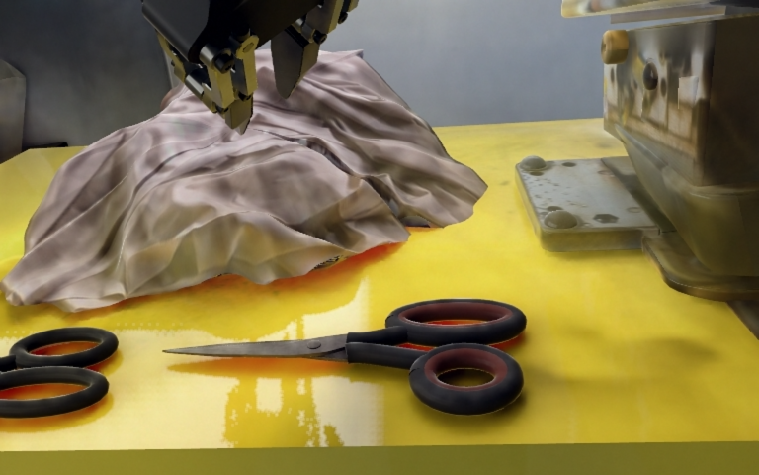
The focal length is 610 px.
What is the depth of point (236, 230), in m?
0.38
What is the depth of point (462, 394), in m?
0.27
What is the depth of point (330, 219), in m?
0.43
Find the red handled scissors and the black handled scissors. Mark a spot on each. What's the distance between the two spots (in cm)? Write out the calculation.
Red handled scissors: at (464, 338), depth ≈ 30.7 cm
Black handled scissors: at (51, 407), depth ≈ 28.3 cm
Gap across the image ≈ 19.6 cm
Depth gap = 30.7 - 28.3 = 2.4 cm
Total distance = sqrt(gap across the image^2 + depth gap^2) = sqrt(19.6^2 + 2.4^2) = 19.7 cm
